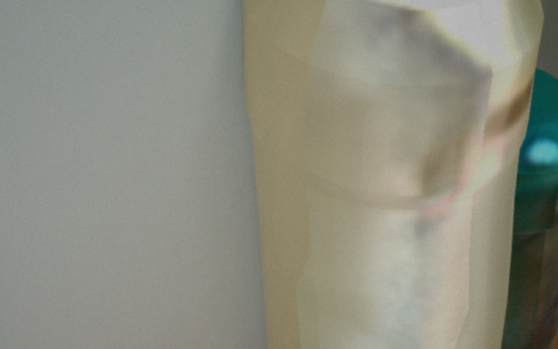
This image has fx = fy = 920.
Operator: What is the depth value of point (343,326), in metres?
Robot: 0.230 m.
Operator: depth of the cream flask seen at (399,132)
Give it in metres.
Robot: 0.190 m.
Operator: I need the actual distance from point (418,7) to the cream flask seen at (399,132), not the on-screen one. Give it in metres.
Robot: 0.026 m.
Operator: Along the viewing direction, how far away is point (394,239), in metres?
Robot: 0.210 m.
Operator: is point (418,7) further away than 0.08 m from cam
Robot: Yes.
Operator: What distance is point (530,59) from the camera at, in metres?
Robot: 0.197 m.
Operator: Say the depth of point (337,6). Give it in metres.
Robot: 0.185 m.
